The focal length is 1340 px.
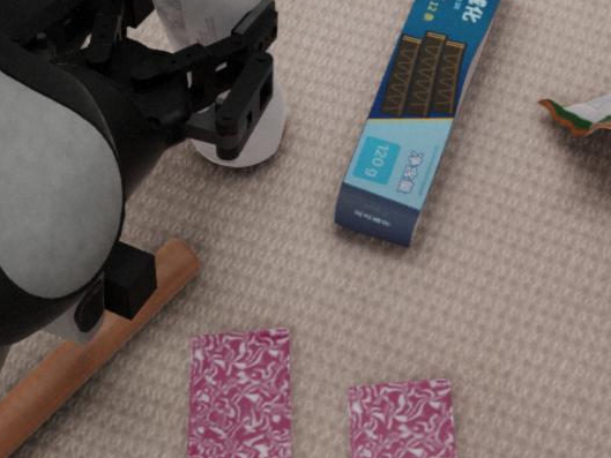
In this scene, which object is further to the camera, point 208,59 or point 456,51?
point 456,51

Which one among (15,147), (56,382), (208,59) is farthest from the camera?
(56,382)

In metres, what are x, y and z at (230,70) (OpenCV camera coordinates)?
(-0.039, -0.083, 0.706)

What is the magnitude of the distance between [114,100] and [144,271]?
92 millimetres

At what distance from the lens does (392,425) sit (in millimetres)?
747

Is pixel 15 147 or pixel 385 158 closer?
pixel 15 147

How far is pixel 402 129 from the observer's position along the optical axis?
79.0cm

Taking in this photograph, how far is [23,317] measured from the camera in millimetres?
464

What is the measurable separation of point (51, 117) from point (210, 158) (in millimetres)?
379

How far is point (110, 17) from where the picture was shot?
2.298ft

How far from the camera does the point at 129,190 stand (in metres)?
0.647

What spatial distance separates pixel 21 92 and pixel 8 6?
32.65 inches

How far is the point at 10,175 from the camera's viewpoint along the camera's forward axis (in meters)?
0.439

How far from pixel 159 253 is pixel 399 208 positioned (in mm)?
143

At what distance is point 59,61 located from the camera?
68.4 cm

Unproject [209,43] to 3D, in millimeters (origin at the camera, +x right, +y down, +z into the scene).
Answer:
(-52, -100, 725)

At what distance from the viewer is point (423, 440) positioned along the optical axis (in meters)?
0.740

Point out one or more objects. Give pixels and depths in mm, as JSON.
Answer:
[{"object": "playing card", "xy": [233, 413], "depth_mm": 761}, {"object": "blue cookie box", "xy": [432, 68], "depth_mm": 812}, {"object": "light brown rod", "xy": [60, 374], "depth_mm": 760}]
